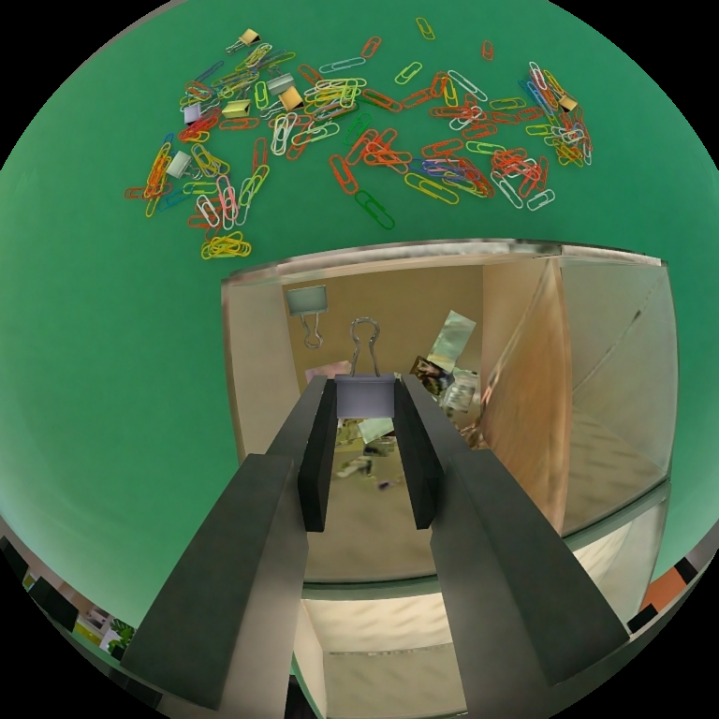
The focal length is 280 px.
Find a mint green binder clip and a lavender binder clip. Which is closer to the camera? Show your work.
Mint green binder clip: at (316, 294), depth ≈ 11.3 cm
Lavender binder clip: at (360, 397), depth ≈ 7.6 cm
Comparison: 7.6 < 11.3
Answer: lavender binder clip
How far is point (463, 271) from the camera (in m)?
0.12
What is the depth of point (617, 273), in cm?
9.2
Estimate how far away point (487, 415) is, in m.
0.12
